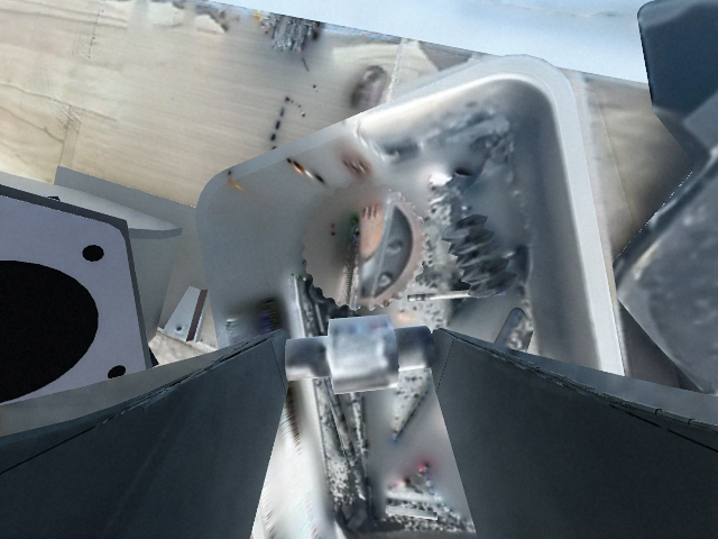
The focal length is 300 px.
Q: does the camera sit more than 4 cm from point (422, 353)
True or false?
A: true
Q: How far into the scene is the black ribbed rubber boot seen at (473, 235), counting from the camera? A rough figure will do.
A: 16 cm
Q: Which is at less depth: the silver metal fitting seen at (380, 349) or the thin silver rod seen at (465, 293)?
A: the silver metal fitting
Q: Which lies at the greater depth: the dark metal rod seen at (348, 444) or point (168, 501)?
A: the dark metal rod seen at (348, 444)
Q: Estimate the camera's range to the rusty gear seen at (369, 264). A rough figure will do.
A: 19 cm
